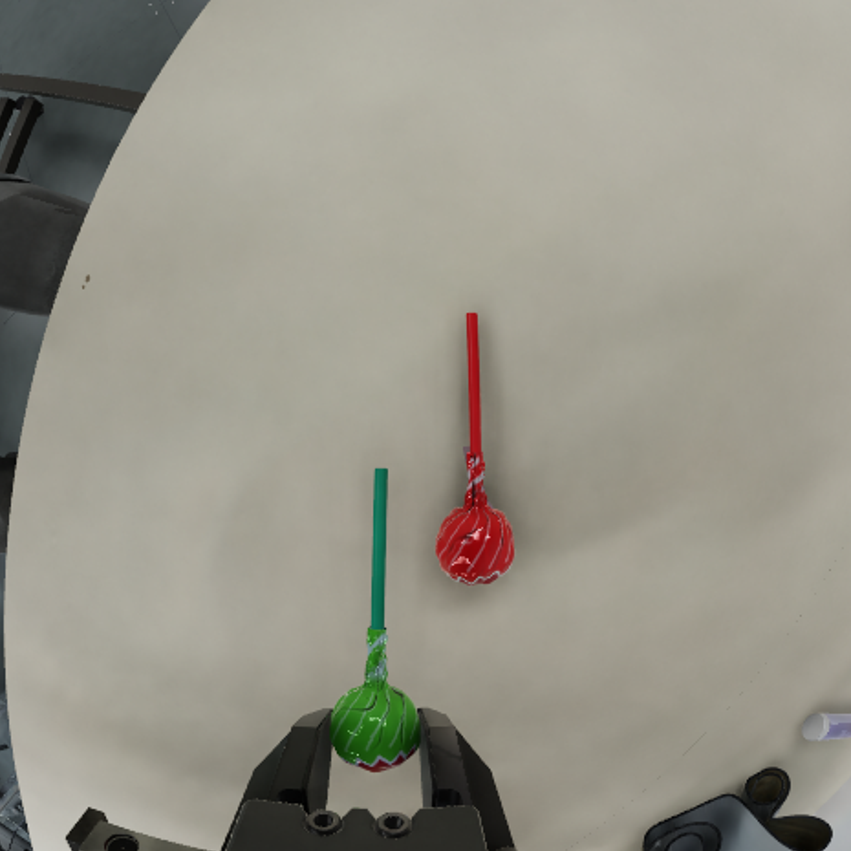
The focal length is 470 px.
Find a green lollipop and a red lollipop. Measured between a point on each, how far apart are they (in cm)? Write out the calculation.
Green lollipop: at (387, 742), depth ~ 10.5 cm
Red lollipop: at (478, 538), depth ~ 14.2 cm
Offset in the image plane ~ 5.6 cm
Depth offset = 14.2 - 10.5 = 3.7 cm
Straight-line distance = sqrt(offset in the image plane**2 + depth offset**2) = sqrt(5.6**2 + 3.7**2) = 6.7 cm
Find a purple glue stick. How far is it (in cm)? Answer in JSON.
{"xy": [809, 731], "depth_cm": 18.9}
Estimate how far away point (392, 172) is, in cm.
14.2
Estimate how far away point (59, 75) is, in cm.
77.4
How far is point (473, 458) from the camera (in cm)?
15.0
